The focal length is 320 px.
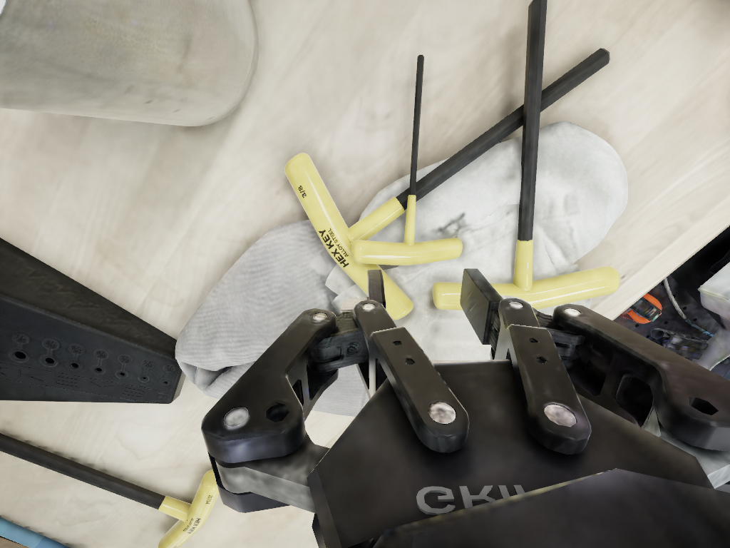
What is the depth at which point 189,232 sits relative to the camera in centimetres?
24.1

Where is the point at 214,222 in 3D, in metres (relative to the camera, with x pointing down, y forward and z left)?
(-0.038, 0.239, 0.112)

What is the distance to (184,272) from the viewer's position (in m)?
0.253

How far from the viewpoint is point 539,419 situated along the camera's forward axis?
7.0 centimetres

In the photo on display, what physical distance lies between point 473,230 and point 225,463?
19.4 centimetres

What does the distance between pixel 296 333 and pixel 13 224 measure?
0.897ft

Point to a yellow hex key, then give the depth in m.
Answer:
(199, 507), 0.325 m

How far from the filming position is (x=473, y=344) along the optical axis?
246 millimetres

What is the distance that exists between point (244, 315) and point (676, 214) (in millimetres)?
327

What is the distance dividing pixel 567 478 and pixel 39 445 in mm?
459

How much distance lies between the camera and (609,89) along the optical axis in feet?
0.693

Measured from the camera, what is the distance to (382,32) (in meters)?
0.197

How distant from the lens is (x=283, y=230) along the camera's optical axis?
230 millimetres

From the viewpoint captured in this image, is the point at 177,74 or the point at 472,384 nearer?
the point at 472,384

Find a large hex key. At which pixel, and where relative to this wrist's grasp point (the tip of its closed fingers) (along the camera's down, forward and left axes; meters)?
[605, 276], offset (-0.003, 0.053, -0.137)

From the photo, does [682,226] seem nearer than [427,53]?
No

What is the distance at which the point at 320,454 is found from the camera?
3.01 inches

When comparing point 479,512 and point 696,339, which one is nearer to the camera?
point 479,512

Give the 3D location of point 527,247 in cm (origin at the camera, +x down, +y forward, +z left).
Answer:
(-1.8, 21.9, -11.1)
